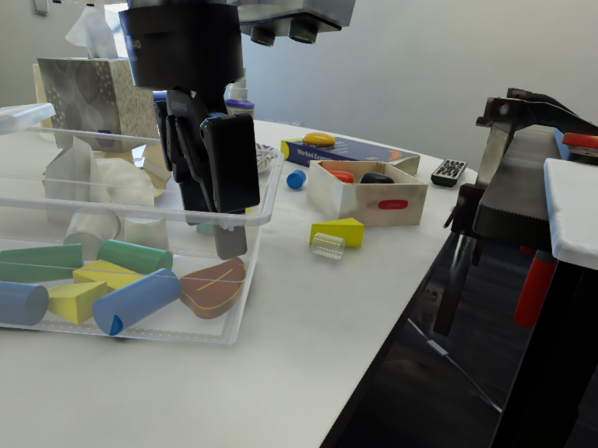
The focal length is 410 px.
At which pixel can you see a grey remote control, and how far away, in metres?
[444, 173], 0.820 metres

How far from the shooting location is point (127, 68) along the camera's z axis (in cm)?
59.6

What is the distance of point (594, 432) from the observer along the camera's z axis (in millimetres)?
1240

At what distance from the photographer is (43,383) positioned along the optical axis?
0.259 m

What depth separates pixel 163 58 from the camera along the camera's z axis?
24.7 cm

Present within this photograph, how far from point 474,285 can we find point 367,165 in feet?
5.342

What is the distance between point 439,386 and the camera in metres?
1.356

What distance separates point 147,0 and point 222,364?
0.238m

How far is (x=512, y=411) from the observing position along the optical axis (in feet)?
1.631

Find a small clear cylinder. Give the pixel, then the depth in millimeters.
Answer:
[325, 244], 452 millimeters

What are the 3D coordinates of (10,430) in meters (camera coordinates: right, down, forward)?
(-0.159, 0.114, 0.226)

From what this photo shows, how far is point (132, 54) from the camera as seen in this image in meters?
0.257

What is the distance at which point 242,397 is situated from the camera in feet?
0.865

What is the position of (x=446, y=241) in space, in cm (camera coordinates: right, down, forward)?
(19.9, 2.4, 55.2)

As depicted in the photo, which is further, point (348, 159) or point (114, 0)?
point (348, 159)

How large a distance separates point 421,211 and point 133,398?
17.68 inches

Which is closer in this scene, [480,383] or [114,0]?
[114,0]

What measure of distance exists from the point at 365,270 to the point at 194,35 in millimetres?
292

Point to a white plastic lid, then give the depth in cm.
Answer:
[12,118], 28.6 cm

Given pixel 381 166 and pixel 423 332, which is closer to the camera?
pixel 381 166
